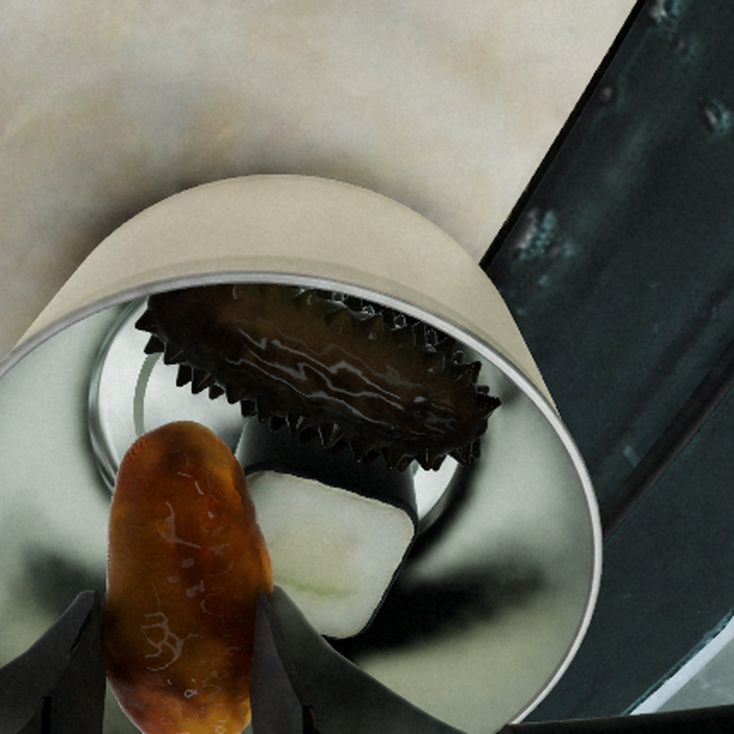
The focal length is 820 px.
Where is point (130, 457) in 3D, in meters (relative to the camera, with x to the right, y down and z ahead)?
(-0.037, 0.014, 0.125)

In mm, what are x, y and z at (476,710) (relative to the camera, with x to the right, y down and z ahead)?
(24, 67, 154)

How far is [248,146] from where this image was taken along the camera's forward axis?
0.17 metres

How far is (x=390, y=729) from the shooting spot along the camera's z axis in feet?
0.26

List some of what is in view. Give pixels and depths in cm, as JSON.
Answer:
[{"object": "black oblong food", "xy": [272, 361], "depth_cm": 15.1}, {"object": "orange brown oval food", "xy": [178, 592], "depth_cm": 12.7}]

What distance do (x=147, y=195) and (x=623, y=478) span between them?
134mm

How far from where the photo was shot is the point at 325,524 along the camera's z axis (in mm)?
167

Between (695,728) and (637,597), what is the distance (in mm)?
186

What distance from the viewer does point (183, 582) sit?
127 mm

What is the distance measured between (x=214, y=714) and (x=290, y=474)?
4.9 centimetres

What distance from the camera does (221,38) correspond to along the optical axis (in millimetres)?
156

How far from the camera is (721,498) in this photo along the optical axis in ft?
0.65

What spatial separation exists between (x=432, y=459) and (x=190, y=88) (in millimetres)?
89

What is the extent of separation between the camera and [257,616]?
133 mm

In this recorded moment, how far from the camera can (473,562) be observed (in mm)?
179
